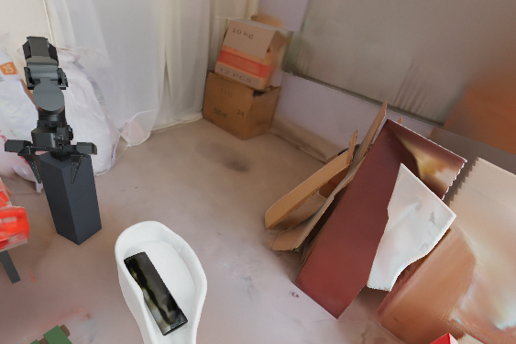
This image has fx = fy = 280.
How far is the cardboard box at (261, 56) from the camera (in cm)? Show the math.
Physical size ≈ 55.6 cm
Endpoints: (218, 45), (285, 63)
Size in pixels = √((285 - 218)² + (63 - 45)²) = 69 px
Distance = focal length × physical size / size in pixels = 280 × 55.6 / 69 = 225.6 cm
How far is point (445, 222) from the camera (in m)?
0.66
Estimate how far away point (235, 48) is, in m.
2.16
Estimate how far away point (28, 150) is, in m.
0.65
